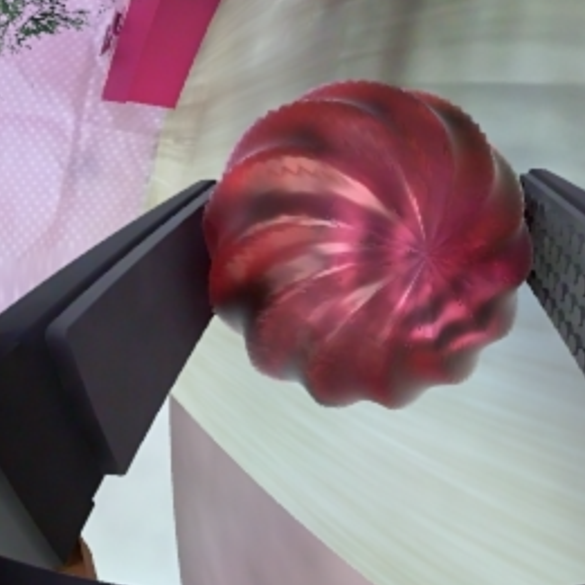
Taking depth into account, point 403,235 and point 244,295 are 26 mm apart.
In terms of distance to the camera, between the red ornament ball at 370,284 and the red gift box at 172,3 the larger belongs to the red gift box.
In this photo, of point 187,34 and point 255,284, the more distant one is point 187,34.
The scene depth at point 403,235 is 63 mm.
Between the red gift box at 172,3 and the red ornament ball at 370,284, the distance is 516 mm.
A string stretched from point 244,280 to point 255,284 would measure 3 mm.
The picture puts point 417,226 at a depth of 63 mm.
